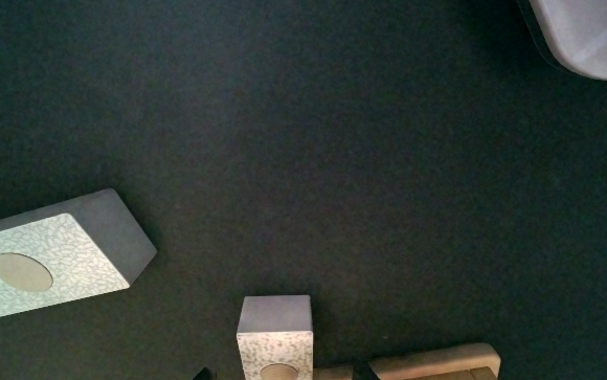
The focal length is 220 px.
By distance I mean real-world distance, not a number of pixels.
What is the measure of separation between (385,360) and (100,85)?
0.203m

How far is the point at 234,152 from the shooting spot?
0.283 ft

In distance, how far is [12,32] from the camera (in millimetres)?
66

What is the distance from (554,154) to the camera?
0.094 m

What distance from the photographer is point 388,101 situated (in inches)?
3.22

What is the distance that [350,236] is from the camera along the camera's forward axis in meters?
0.106

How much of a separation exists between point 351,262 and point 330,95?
7.9 centimetres

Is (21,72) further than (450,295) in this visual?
No

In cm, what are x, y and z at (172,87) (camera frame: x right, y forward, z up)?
(-4.6, 7.6, 3.6)

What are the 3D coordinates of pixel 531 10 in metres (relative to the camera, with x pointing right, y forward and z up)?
(0.056, 0.059, 0.044)

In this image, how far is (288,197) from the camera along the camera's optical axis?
9.6 cm

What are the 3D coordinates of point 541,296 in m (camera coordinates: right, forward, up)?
(0.133, 0.131, -0.060)

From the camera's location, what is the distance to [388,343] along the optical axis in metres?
0.143

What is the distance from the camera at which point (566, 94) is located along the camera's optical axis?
0.278 ft

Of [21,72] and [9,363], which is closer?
[21,72]

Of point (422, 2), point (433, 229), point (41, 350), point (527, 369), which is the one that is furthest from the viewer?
point (527, 369)

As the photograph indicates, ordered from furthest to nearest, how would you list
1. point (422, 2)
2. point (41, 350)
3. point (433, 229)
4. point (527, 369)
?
point (527, 369)
point (41, 350)
point (433, 229)
point (422, 2)

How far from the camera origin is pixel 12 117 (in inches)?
3.00

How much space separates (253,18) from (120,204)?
0.290ft

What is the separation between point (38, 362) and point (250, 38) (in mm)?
236

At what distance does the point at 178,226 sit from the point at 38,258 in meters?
0.047

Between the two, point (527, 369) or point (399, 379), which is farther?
point (527, 369)

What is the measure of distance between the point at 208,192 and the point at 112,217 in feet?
0.124
